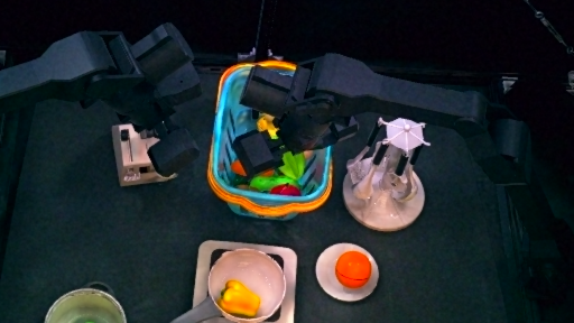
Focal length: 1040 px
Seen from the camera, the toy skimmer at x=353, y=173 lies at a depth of one hundred seventy centimetres.
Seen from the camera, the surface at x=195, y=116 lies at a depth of one hundred seventy-eight centimetres.
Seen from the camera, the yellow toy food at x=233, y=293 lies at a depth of one hundred fifty-two centimetres.
